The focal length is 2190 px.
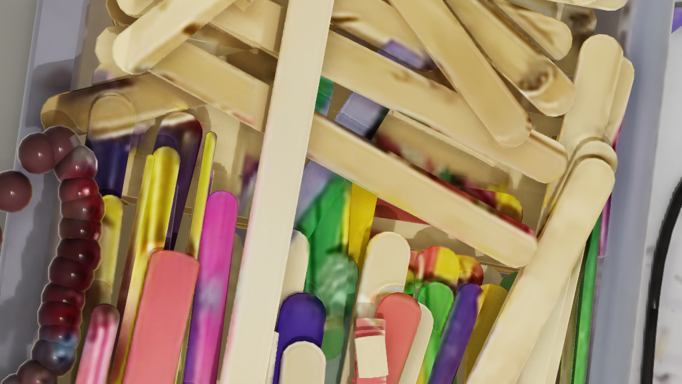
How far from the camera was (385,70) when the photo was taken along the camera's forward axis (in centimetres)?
46.9

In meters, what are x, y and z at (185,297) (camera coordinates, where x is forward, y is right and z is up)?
(0.461, -0.033, -0.022)

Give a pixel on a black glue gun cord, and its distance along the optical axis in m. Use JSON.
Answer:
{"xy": [649, 343], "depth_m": 0.543}

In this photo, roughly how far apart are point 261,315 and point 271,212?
22 millimetres

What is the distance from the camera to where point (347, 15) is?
0.471 meters

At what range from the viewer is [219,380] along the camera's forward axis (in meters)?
0.458

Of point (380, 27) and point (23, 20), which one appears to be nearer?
point (380, 27)

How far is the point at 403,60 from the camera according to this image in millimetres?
472

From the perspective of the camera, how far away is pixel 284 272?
0.459 meters

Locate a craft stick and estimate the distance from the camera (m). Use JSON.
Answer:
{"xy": [350, 57], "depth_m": 0.468}

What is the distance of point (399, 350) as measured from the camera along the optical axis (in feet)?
1.533

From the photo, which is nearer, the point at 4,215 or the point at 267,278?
the point at 267,278

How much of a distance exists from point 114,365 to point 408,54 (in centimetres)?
9.1

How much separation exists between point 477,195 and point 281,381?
63 millimetres

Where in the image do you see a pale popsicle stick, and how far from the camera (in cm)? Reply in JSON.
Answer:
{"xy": [279, 198], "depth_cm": 45.9}

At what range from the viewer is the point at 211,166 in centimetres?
46.5

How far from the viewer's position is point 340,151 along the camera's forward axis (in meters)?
0.466

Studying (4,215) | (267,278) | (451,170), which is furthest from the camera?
(4,215)

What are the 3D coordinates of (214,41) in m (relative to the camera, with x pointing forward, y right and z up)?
(0.476, -0.027, 0.033)

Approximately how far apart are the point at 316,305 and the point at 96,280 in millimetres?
47
